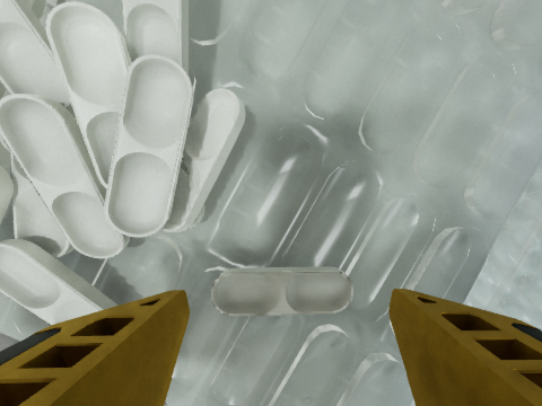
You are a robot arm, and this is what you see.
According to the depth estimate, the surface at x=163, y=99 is 0.08 metres from the camera.
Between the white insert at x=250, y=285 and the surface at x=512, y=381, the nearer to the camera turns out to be the surface at x=512, y=381.
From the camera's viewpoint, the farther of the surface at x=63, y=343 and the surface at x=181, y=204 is the surface at x=181, y=204.
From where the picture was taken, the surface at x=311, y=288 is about 0.10 metres away.
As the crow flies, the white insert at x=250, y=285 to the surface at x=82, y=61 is 0.10 metres.
